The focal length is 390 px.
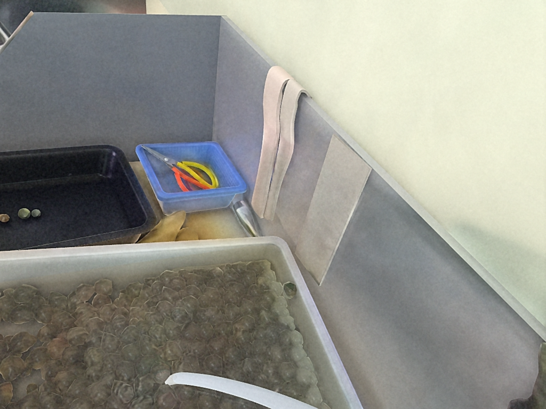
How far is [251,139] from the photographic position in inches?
27.81

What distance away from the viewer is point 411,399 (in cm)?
45.0

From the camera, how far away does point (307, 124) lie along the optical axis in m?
0.534

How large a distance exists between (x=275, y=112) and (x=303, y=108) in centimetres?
4.5

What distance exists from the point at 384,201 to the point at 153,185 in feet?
1.397

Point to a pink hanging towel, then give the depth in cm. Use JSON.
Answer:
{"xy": [273, 98], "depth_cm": 56.0}

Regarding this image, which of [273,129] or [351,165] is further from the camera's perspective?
[273,129]

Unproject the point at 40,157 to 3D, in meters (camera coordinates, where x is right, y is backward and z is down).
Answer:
(-0.410, -0.687, -0.082)

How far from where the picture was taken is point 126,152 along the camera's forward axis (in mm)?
824

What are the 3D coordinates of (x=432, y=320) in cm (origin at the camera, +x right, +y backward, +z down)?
(16.3, -39.7, 11.8)

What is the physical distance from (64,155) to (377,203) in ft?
1.874

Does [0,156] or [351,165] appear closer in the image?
[351,165]

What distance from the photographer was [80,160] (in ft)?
2.385

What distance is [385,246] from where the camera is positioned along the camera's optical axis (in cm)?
44.0

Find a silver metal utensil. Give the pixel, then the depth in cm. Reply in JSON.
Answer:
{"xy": [243, 214], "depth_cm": 76.0}

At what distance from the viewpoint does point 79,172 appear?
736 mm

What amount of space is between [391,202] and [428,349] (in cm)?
15.9

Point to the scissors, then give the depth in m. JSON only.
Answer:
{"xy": [177, 171], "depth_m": 0.781}

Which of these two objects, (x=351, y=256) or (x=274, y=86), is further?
(x=274, y=86)

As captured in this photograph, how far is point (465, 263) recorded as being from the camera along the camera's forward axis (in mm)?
349
